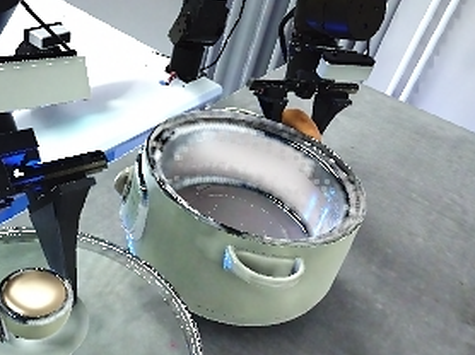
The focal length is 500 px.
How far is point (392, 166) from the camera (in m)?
0.89
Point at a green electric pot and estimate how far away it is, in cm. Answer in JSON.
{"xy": [238, 176], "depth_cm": 65.0}
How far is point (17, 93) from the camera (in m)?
0.24
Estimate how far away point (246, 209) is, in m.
0.61
